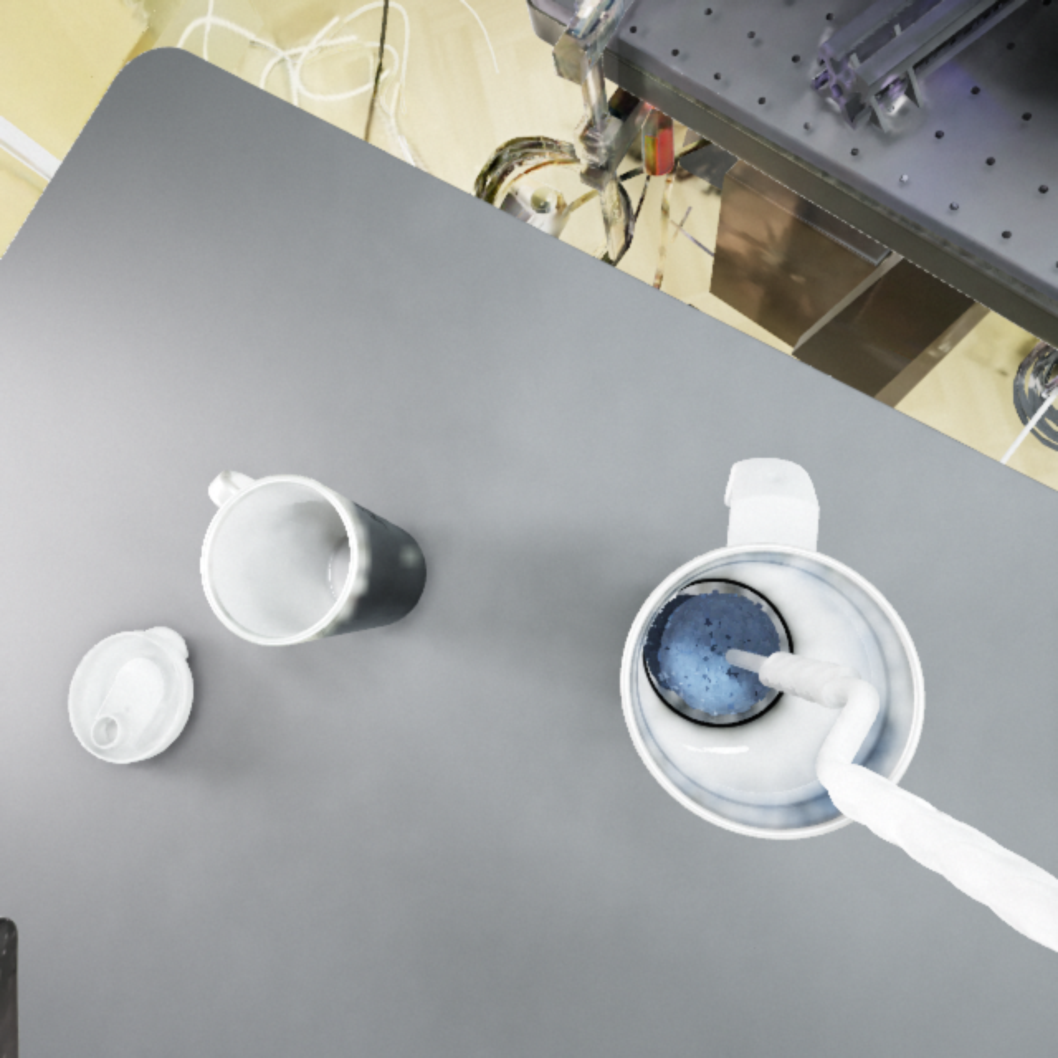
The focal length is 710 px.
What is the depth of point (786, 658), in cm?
27.4
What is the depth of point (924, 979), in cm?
38.4
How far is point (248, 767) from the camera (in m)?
0.475
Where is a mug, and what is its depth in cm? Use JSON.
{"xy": [343, 557], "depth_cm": 47.1}
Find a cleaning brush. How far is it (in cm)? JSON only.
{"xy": [726, 655], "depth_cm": 33.7}
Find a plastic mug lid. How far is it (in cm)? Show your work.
Location: (128, 724)
Edges: (120, 633), (141, 760)
Span in the image = sqrt((141 - 120)**2 + (760 - 633)**2) = 129 px
Real span ~ 8.6 cm
Depth = focal length * real span / span in the image = 710 * 8.6 / 129 = 47.3 cm
